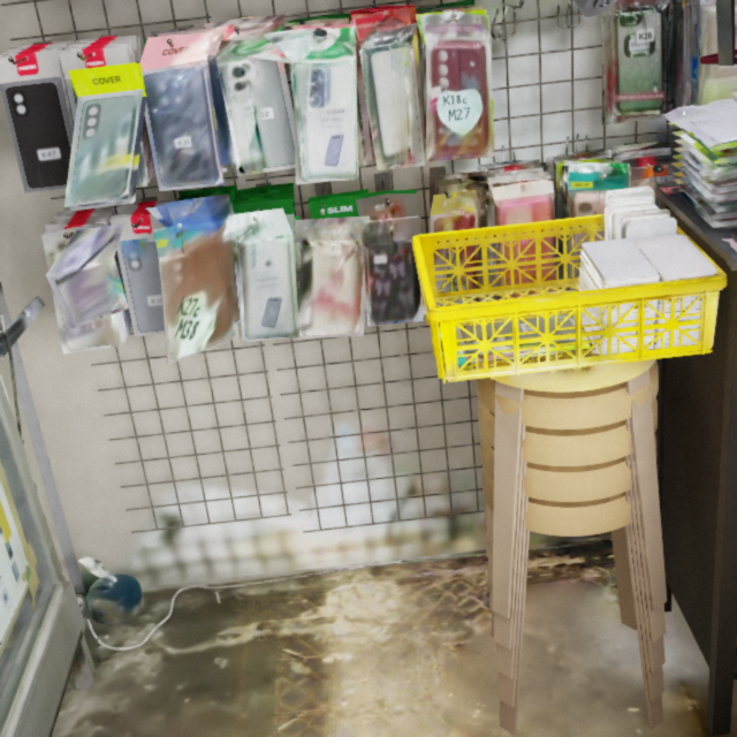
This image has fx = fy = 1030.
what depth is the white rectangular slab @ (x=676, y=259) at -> 1.41m
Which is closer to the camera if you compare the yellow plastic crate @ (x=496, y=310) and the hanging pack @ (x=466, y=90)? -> The yellow plastic crate
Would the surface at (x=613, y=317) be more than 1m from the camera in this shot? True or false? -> True
